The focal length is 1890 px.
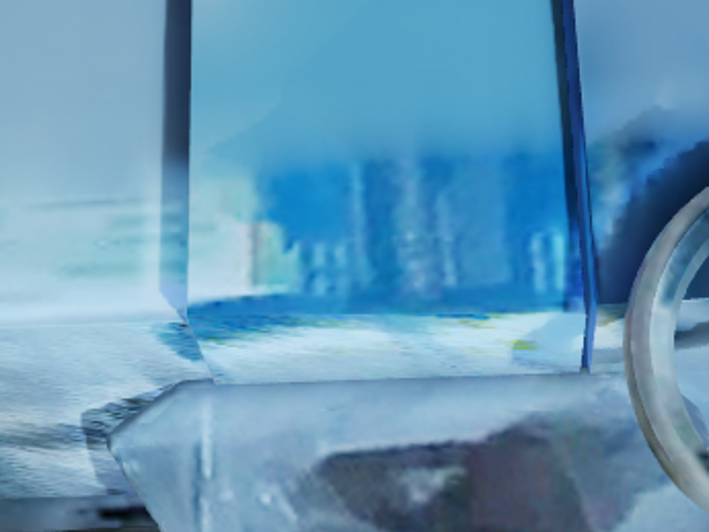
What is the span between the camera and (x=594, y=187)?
469 mm

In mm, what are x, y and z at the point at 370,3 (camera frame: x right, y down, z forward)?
(4, -70, 503)

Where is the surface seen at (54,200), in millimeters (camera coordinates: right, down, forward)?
(-77, -17, 497)

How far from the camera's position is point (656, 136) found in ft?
1.554

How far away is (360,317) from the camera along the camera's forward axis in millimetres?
469

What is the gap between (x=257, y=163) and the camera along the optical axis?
486 mm

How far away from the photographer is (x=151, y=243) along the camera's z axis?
491mm

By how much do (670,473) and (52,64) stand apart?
20.1cm

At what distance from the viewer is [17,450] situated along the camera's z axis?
0.577 meters

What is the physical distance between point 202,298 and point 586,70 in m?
0.113

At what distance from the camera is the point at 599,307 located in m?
0.458

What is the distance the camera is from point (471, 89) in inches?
19.31

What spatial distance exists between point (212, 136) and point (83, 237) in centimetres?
4.2

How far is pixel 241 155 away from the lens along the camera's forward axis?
0.488 metres

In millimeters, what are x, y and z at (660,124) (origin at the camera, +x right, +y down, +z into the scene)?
(77, -36, 475)

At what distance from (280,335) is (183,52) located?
3.35 inches
